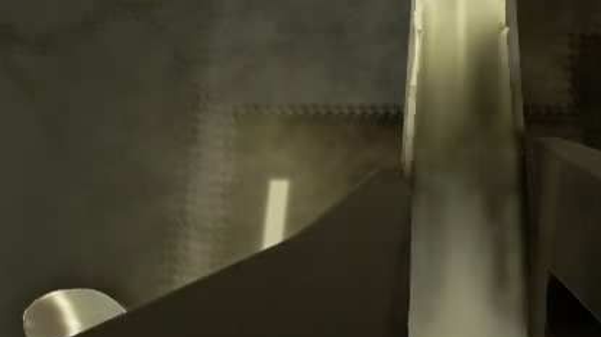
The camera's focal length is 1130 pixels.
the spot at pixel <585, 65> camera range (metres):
0.330
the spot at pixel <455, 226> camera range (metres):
0.098
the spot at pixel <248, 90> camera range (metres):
0.358
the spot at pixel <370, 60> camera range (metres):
0.350
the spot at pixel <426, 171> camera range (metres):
0.096
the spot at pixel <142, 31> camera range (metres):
0.377
